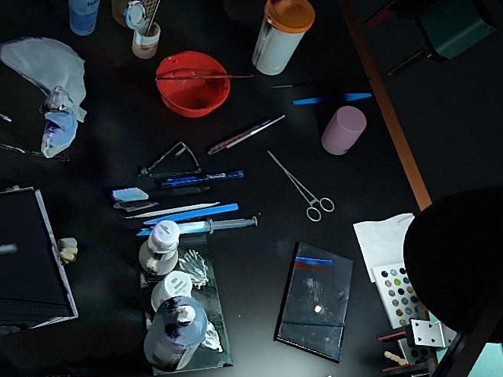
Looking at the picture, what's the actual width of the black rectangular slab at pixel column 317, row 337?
Best guess: 84 mm.
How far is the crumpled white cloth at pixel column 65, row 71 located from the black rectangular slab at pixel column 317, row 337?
512 mm
